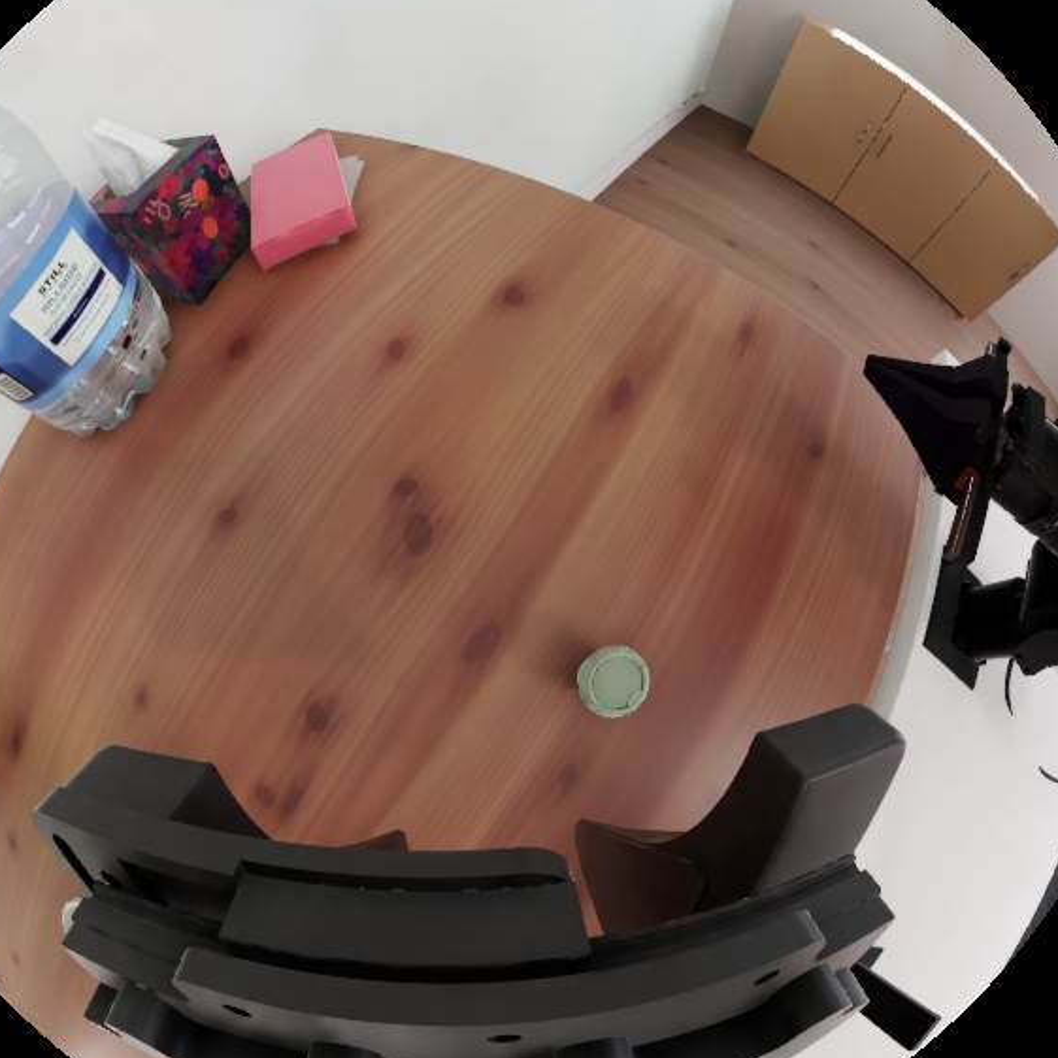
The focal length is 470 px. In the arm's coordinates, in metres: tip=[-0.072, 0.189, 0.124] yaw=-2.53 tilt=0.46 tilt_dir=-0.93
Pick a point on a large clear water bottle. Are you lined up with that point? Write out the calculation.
Large clear water bottle: at (51, 272)
Where the gripper would land: (488, 757)
Gap right in the picture ≈ -0.245 m
Gap up in the picture ≈ 0.264 m
Picture right, in the arm's axes = (cos(yaw), sin(yaw)) = (cos(-2.53), sin(-2.53)) = (-0.819, -0.574)
Picture up, in the arm's axes = (-sin(yaw), cos(yaw)) = (0.574, -0.819)
Move = gap right × picture right + gap up × picture up = -0.245 × (-0.819, -0.574) + 0.264 × (0.574, -0.819) = (0.352, -0.076) m
Goal = tip + move = (-0.072, 0.189) + (0.352, -0.076) = (0.280, 0.113) m
Length of the move = √(0.352² + (-0.076)²) = 0.360 m
Lined up (within 0.02 m)? 0.360 ≥ 0.02, so no
